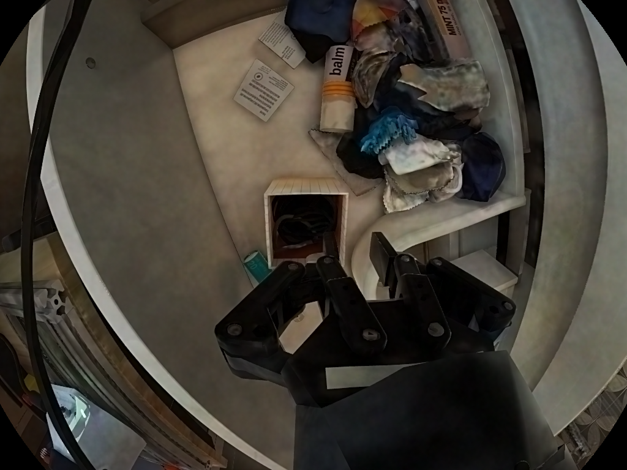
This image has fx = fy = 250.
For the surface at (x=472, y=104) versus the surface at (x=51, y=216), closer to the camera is the surface at (x=472, y=104).
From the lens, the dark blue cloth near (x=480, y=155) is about 19.7 centimetres away.
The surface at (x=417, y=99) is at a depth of 17.9 centimetres.
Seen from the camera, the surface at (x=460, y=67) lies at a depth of 15.1 centimetres.
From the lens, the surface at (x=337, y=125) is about 20.5 centimetres away.
